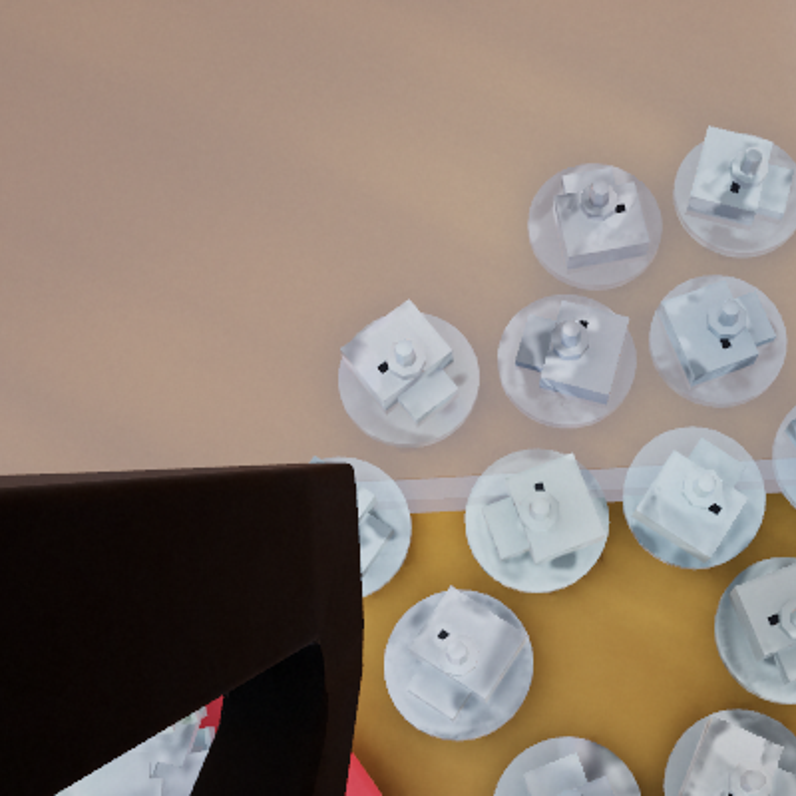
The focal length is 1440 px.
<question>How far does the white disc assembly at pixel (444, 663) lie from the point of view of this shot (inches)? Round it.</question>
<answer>Around 12 in</answer>
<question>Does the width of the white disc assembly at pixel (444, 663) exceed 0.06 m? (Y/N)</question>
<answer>N</answer>
